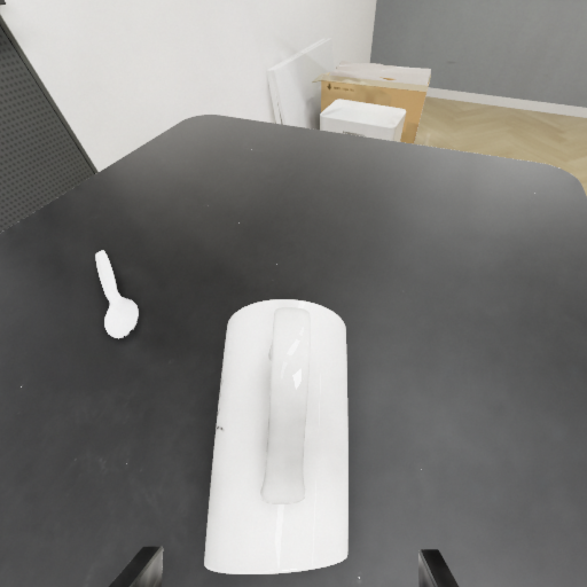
What left-right and up-down translation of the end effector aligns it with the white spoon at (119, 321), leaving depth alone? Roughly is fine. Answer in a sentence.

To line the gripper up with the white spoon at (119, 321), it should move 18 cm to the left and 10 cm up.

how much sideways and how much vertical for the gripper to target the surface at (513, 297)
Roughly is fine. Answer in a sentence.

The planar move that aligns the end effector with the surface at (513, 297) is 20 cm to the right and 12 cm up.

What left-right shift would put the TCP in line with the surface at (364, 537)? Roughly is fine. Answer in a sentence.

Seen from the wrist camera, the surface at (364, 537) is offset from the fingertips by 4 cm to the right.

Would the white spoon at (119, 321) remain out ahead of the end effector after it moves 30 cm forward? Return a boolean.

False

